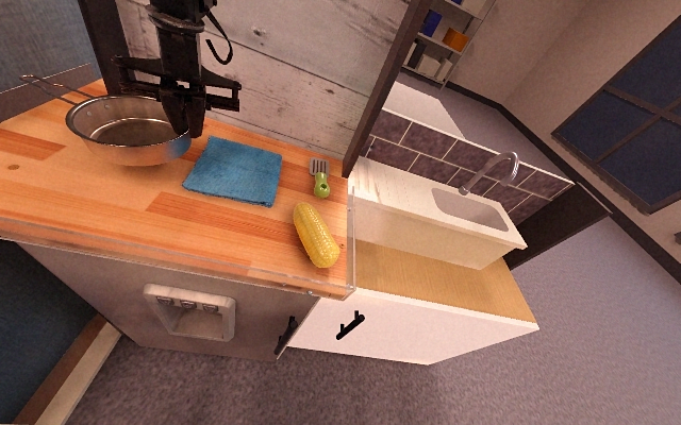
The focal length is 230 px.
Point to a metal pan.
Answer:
(121, 117)

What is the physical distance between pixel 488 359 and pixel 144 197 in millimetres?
1132

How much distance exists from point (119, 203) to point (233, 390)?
22.16 inches

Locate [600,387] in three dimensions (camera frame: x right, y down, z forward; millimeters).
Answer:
(1072, 721, 951)

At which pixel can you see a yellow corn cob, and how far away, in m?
(327, 256), 0.241 m

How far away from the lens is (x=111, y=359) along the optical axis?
53.4cm

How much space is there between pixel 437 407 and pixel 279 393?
48.0 centimetres

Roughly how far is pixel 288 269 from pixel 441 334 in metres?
0.445

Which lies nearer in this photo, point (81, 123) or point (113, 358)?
point (81, 123)

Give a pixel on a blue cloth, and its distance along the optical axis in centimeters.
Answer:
(256, 183), 30.5 centimeters

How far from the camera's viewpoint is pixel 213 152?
315 millimetres

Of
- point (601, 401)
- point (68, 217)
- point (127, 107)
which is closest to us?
point (68, 217)

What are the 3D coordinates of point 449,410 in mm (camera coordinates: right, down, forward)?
(332, 605, 703)

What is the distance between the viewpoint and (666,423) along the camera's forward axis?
0.944 meters

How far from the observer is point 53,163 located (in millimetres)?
237

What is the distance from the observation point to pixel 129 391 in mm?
511

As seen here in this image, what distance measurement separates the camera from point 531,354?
942 mm

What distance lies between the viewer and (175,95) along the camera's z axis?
0.223m

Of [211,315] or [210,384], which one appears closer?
[211,315]

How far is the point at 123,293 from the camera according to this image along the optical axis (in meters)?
0.325
